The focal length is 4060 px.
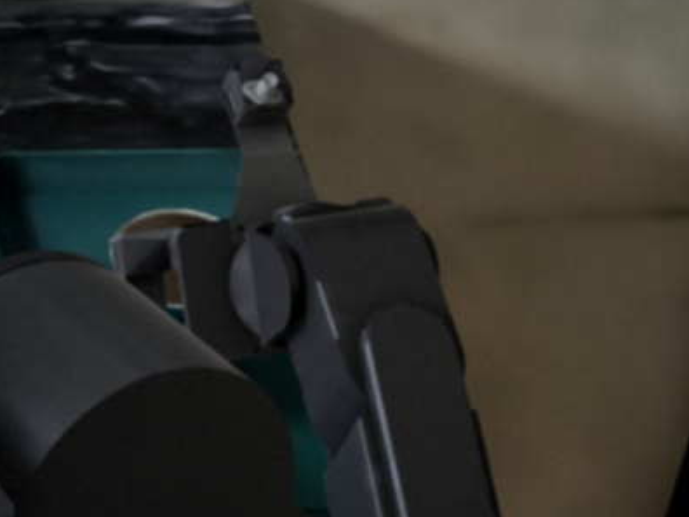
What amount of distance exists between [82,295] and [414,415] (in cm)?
35.3

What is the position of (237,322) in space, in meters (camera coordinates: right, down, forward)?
(-0.050, 0.030, 1.916)

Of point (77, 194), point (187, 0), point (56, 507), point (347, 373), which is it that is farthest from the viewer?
point (187, 0)

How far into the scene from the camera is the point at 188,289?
1907 mm

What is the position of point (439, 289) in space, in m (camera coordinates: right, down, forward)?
(0.043, 0.014, 1.826)

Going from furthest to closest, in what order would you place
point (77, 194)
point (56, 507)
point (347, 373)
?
point (77, 194) > point (347, 373) > point (56, 507)

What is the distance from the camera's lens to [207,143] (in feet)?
7.546

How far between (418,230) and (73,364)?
17.60 inches

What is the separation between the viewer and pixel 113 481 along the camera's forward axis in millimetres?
1414

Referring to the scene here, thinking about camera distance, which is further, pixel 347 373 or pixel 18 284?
pixel 347 373

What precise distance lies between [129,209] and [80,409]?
0.852 meters

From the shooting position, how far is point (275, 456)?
145.4 cm

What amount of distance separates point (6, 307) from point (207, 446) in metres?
0.089

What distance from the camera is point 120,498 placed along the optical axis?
142.0cm

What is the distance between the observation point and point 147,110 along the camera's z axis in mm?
2313

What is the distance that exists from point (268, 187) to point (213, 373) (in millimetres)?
508

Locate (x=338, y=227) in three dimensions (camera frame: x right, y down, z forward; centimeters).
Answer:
(-0.3, -1.4, 183.1)

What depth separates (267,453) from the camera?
1451 mm

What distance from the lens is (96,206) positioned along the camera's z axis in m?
2.240

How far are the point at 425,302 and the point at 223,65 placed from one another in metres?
0.559

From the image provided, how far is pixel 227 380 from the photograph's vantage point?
1.425 meters

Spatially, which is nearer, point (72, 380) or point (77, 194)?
point (72, 380)
